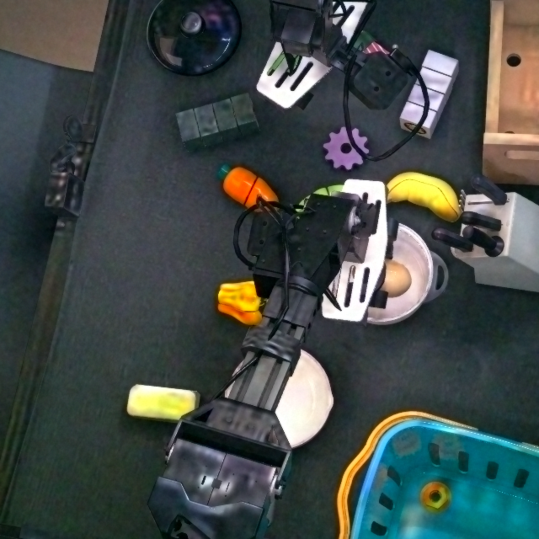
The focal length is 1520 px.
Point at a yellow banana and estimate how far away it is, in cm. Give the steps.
Location: (432, 188)
Edge pixels: (421, 205), (430, 176)
Span in pixels = √((430 − 421)² + (205 − 176)²) = 30 px
Actual span ≈ 3.5 cm
Depth = focal length × actual span ÷ span in pixels = 1520 × 3.5 ÷ 30 = 177.3 cm
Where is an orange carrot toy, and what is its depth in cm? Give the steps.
Location: (242, 188)
Edge pixels: (228, 194), (241, 167)
Span in pixels = √((241 − 228)² + (194 − 167)²) = 30 px
Actual span ≈ 3.5 cm
Depth = focal length × actual span ÷ span in pixels = 1520 × 3.5 ÷ 30 = 177.3 cm
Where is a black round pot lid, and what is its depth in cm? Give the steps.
Location: (210, 35)
Edge pixels: (146, 38), (240, 38)
Span in pixels = 240 − 146 = 94 px
Actual span ≈ 11.6 cm
Depth = focal length × actual span ÷ span in pixels = 1520 × 11.6 ÷ 94 = 187.6 cm
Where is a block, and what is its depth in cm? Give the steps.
Location: (226, 121)
Edge pixels: (221, 101), (232, 139)
Span in pixels = √((232 − 221)² + (139 − 101)²) = 40 px
Actual span ≈ 4.9 cm
Depth = focal length × actual span ÷ span in pixels = 1520 × 4.9 ÷ 40 = 186.2 cm
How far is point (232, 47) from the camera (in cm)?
183.5
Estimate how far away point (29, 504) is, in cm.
173.6
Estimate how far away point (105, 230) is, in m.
1.807
